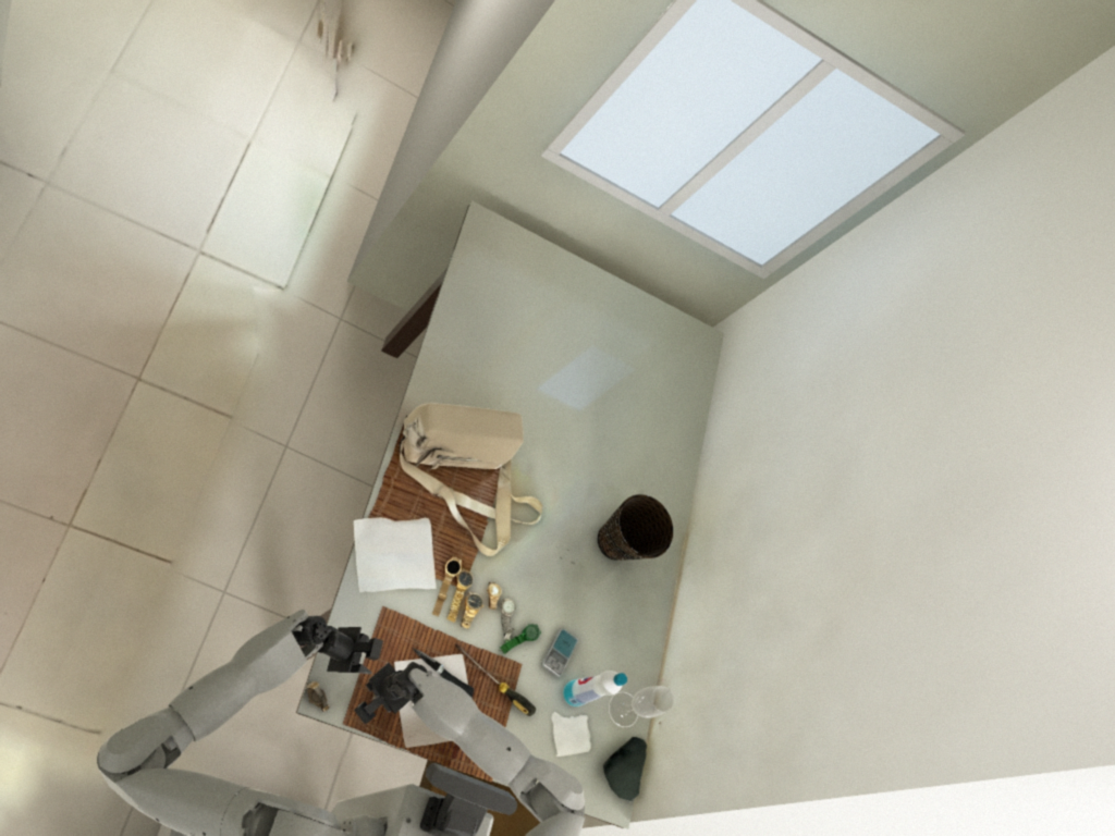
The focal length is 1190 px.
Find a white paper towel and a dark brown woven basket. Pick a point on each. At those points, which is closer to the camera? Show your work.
White paper towel: at (384, 539), depth: about 308.5 cm
Dark brown woven basket: at (630, 538), depth: about 343.4 cm
Comparison: 308.5 < 343.4
Closer to the camera: white paper towel
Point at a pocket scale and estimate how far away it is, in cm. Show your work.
Location: (560, 648)
Opposite edges: (549, 672), (569, 633)
Size in pixels = sqrt((569 - 549)^2 + (672 - 633)^2) = 44 px
Real size: about 12.0 cm
Depth = focal length * real size / size in pixels = 1190 * 12.0 / 44 = 324.5 cm
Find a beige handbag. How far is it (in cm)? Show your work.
Location: (444, 445)
Opposite edges: (441, 498), (522, 421)
Size in pixels = sqrt((522 - 441)^2 + (498 - 421)^2) = 112 px
Real size: about 29.9 cm
Depth = focal length * real size / size in pixels = 1190 * 29.9 / 112 = 317.7 cm
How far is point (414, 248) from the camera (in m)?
4.01
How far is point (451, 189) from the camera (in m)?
3.69
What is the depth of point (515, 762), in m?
2.68
